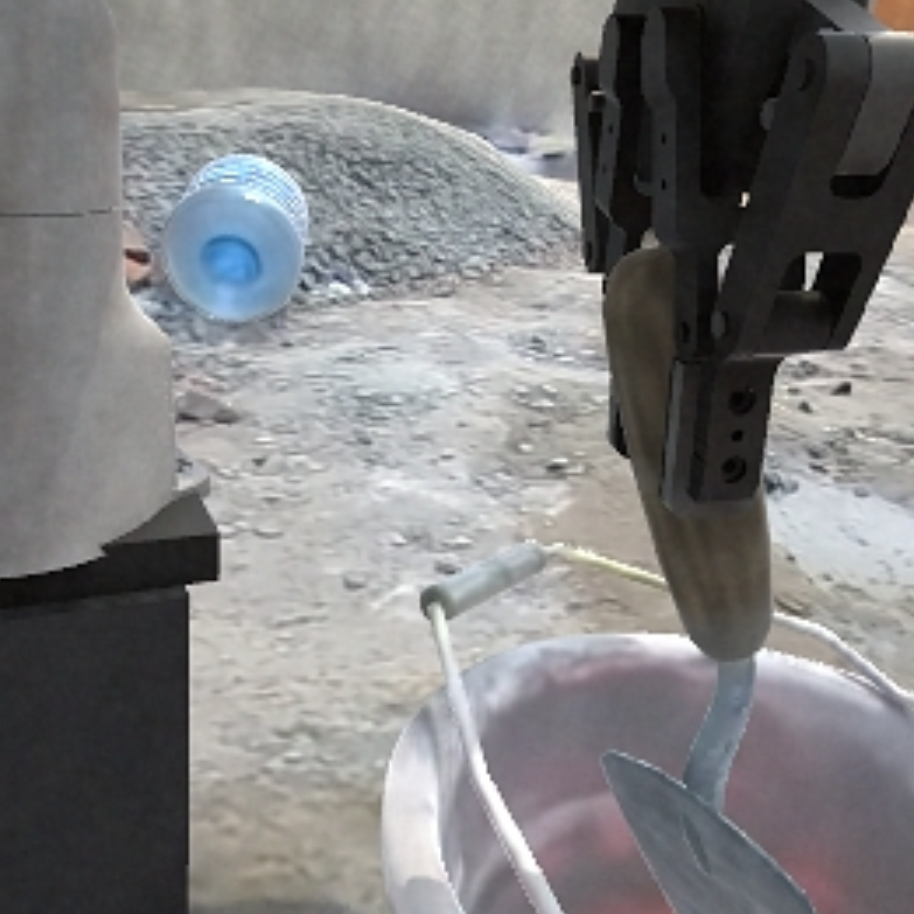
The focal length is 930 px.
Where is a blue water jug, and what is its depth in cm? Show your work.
Location: (257, 222)
Edges: (161, 238), (308, 238)
Apparent span = 308 - 161 = 147 px
Real span ≈ 26.8 cm
Distance = focal length * real span / apparent span = 930 * 26.8 / 147 = 169.6 cm
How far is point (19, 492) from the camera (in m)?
0.367
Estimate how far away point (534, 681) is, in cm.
38.6
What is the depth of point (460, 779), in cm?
34.0
